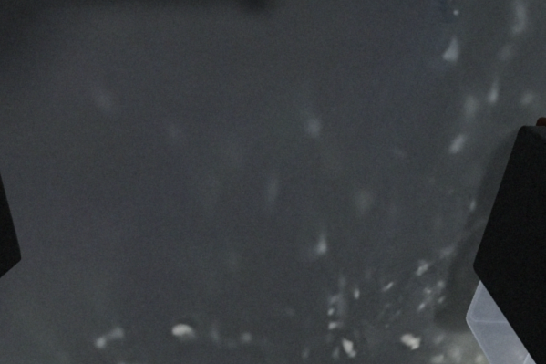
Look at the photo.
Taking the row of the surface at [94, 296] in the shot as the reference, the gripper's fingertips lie above it.
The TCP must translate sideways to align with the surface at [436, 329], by 10.2 centimetres to the right.
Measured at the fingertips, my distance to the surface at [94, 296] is 15.5 centimetres.
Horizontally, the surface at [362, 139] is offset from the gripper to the right.
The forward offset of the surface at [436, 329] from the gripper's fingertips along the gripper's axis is 12.4 centimetres.
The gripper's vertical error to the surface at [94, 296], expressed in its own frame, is 10.5 centimetres down.
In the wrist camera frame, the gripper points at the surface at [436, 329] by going down.
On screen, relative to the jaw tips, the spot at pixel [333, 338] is lower.
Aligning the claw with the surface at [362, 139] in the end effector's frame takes 4.8 centimetres to the right and 4.7 centimetres down.
